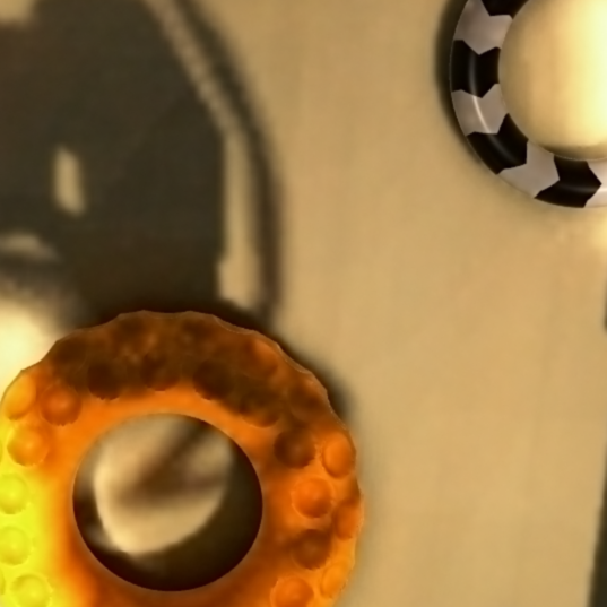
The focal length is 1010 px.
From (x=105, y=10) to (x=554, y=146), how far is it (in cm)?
10.6

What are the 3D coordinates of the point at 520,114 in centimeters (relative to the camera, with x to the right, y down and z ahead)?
(4.9, -4.3, 23.1)

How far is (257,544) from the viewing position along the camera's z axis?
0.23 meters

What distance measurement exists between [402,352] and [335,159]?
4.7cm

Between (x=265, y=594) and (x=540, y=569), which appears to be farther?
(x=540, y=569)

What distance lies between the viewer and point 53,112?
0.23 metres

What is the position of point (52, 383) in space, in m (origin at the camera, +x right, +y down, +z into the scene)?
(-0.054, 0.017, 0.214)

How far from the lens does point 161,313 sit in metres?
0.23

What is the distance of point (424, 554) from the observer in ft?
0.80

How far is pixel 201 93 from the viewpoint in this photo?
229 millimetres

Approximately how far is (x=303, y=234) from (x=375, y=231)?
1.7cm

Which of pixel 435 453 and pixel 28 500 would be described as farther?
pixel 435 453

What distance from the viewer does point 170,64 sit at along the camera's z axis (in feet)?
0.75

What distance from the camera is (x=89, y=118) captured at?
0.751 ft

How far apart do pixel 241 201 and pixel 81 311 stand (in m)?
0.04

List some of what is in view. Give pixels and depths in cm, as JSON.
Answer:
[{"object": "thick orange-yellow ring", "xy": [68, 391], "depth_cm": 21.5}]

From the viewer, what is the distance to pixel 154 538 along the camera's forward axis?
0.24 metres

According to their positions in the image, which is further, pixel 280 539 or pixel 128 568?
pixel 128 568
